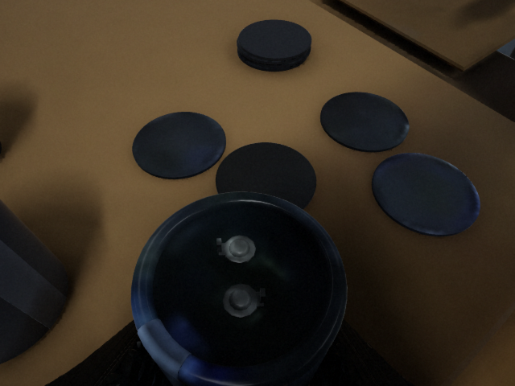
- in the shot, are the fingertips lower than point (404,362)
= no
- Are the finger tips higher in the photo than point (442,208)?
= no
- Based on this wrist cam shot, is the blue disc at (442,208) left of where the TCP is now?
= no
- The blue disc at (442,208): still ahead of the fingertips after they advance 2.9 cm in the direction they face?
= yes
